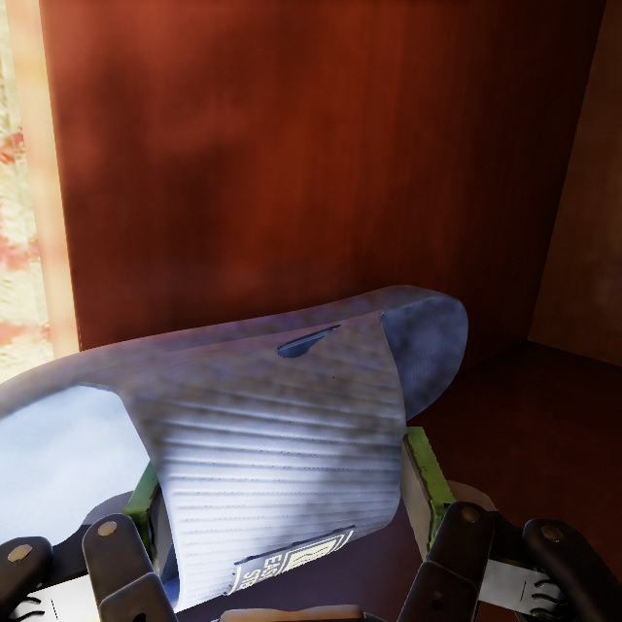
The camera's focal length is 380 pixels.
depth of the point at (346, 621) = 8 cm
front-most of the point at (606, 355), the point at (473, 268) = the point at (473, 268)
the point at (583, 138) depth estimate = 49 cm
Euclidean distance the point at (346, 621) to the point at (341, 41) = 26 cm
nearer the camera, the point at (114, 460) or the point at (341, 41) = the point at (114, 460)
